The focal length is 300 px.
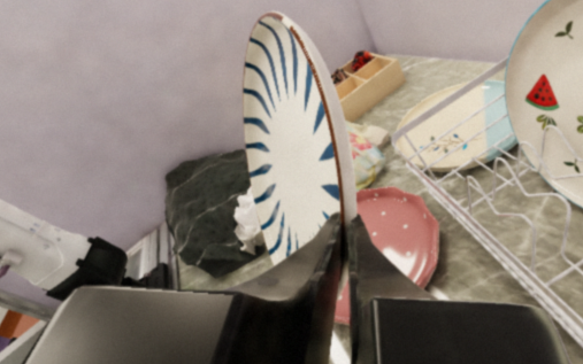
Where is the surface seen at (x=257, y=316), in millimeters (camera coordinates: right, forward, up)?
(-4, 40, -17)

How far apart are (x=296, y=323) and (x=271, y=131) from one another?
0.210 m

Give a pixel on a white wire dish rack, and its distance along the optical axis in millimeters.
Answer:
(543, 294), 168 millimeters

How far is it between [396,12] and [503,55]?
28.0 centimetres

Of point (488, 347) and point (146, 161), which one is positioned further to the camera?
point (146, 161)

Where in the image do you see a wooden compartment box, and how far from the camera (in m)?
[386, 74], 0.597 m

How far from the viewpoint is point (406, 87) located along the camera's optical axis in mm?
600

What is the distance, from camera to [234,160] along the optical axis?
0.744 m

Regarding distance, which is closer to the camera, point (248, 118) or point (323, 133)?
point (323, 133)

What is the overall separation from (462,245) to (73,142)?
0.751 meters

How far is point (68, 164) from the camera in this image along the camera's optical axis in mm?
716

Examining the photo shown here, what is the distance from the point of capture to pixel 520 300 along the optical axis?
23.8 cm

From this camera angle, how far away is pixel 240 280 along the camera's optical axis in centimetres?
50.3

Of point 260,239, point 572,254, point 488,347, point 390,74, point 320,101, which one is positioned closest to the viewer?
point 488,347

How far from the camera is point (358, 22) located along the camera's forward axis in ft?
2.529

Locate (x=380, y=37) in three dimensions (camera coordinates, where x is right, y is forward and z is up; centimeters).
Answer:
(25.0, 76.4, 39.2)

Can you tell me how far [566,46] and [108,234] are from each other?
0.907 meters

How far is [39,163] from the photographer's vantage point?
2.297 ft

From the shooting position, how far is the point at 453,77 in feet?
1.725
